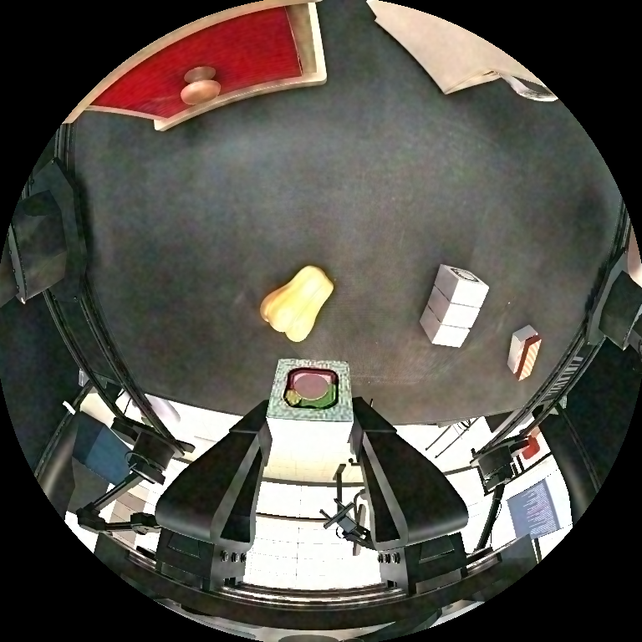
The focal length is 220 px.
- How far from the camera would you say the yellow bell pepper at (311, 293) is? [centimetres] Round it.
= 17
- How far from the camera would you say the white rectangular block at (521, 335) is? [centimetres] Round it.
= 22
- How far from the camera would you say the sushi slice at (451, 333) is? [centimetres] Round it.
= 18
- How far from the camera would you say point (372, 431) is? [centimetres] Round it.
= 8
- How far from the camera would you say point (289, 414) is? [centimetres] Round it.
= 9
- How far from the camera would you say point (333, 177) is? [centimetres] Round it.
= 15
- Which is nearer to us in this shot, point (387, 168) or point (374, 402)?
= point (387, 168)
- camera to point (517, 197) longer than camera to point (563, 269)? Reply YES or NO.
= NO
